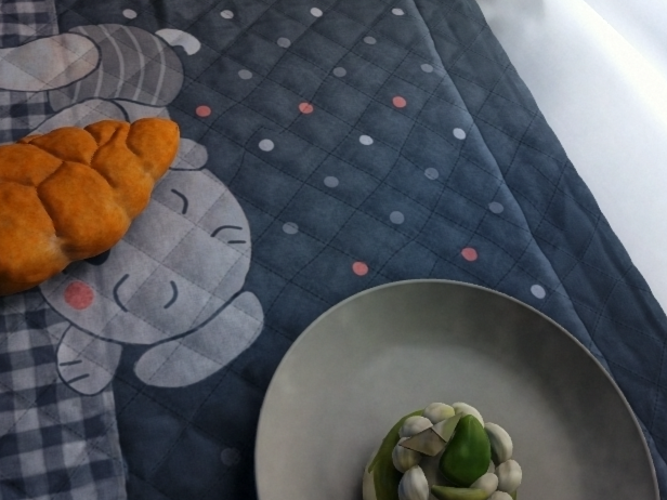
Say the depth of pixel <497, 410>. (Unit: centimeters) Tell me briefly.
Answer:
I'd say 37.6 centimetres.
Who is nearer to the camera, pixel <301, 405> or pixel <522, 166>? Tell me briefly.
Answer:
The closer one is pixel <301, 405>.
Report the depth value at pixel <383, 328>. (Unit: centimeters) Tell me briefly.
Answer:
Looks like 38.2 centimetres.
From the camera's point of view, is pixel <317, 202> or pixel <392, 36> farther away? Tell me briefly.
Answer:
The farther one is pixel <392, 36>.
Report the point-to-point distance between pixel <522, 166> and pixel <383, 328>. (Unit: centimeters) Tell me briefly.
Answer:
It's about 17.6 centimetres.
i need the depth for pixel <289, 79>
(Unit: centimeters) Tell me briefly.
Answer:
I'd estimate 49.1 centimetres.
